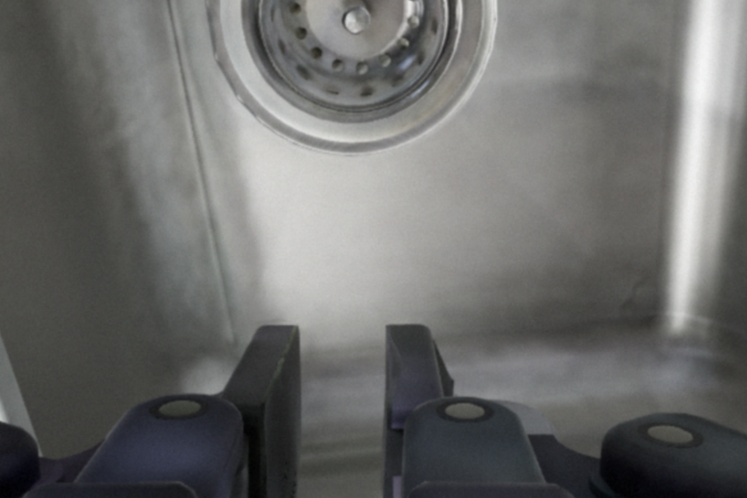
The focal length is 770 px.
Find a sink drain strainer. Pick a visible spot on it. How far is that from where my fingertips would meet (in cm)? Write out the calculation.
Where the fingertips would meet: pixel (342, 390), depth ≈ 12.1 cm
Sink drain strainer: pixel (351, 14), depth ≈ 32.6 cm
Ahead = object depth − fingertip depth = 32.6 − 12.1 = 20.5 cm
Right of the fingertips ≈ -0.6 cm
Down from the fingertips ≈ -11.6 cm
Total distance = √(ahead² + right² + down²) = √(20.5² + (-0.6)² + (-11.6)²) = 23.6 cm
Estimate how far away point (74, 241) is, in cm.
28.9
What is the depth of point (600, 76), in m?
0.33
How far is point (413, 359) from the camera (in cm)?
10.1
